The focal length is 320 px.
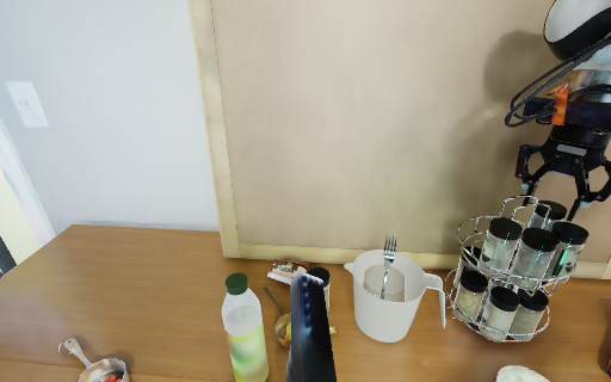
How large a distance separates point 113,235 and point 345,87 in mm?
749

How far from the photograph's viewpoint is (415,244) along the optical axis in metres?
0.725

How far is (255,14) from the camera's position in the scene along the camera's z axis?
0.569 m

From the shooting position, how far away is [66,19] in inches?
28.17

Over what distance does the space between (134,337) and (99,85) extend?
58.8cm

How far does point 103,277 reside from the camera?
2.454 feet

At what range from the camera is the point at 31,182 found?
94.0 centimetres

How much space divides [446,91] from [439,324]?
44.0 cm

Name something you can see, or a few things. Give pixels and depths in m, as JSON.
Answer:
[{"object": "white plastic measuring jug", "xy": [369, 315], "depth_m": 0.556}, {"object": "green bottle", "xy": [246, 363], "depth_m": 0.479}, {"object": "spice jar", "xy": [499, 258], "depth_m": 0.503}]

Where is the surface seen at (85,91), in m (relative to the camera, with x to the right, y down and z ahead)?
(-0.543, -0.246, 0.790)

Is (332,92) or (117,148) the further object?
(117,148)

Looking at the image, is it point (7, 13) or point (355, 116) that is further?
point (7, 13)

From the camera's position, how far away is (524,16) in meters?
0.526

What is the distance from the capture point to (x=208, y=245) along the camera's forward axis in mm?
849

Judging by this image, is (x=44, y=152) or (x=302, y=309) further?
(x=44, y=152)

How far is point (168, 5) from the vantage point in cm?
67.9

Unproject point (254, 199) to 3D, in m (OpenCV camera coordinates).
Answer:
(-0.115, 0.020, 0.724)

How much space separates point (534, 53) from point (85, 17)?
0.905 meters
